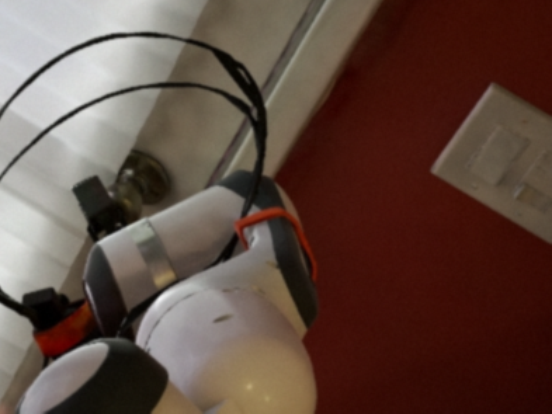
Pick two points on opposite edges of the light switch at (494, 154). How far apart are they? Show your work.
Actual size ≈ 2.8 cm
Endpoints: (483, 146), (509, 165)
Size in pixels = sqrt((509 - 483)^2 + (165 - 146)^2) = 32 px
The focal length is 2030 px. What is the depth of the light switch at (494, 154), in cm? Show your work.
Distance from the camera = focal length * actual size / size in pixels = 2030 * 2.8 / 32 = 177.6 cm
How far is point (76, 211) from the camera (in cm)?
200.7
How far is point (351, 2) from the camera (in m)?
1.69
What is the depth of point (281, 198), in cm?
161.2
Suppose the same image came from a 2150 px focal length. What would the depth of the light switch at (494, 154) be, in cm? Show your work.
Distance from the camera = focal length * actual size / size in pixels = 2150 * 2.8 / 32 = 188.1 cm
